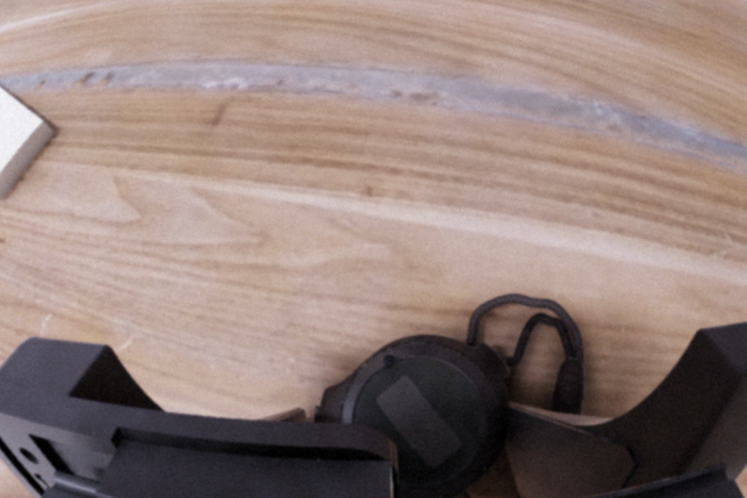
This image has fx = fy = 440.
Tell me the along-axis distance from the gripper's tips to point (x=429, y=82). No need to be exact. Spell it out.
Answer:
Fourteen centimetres.
For the fingers to point straight at point (x=429, y=82), how much horizontal and vertical travel is needed? No need to be exact. Spell it out.
Answer:
Right two centimetres; up ten centimetres.
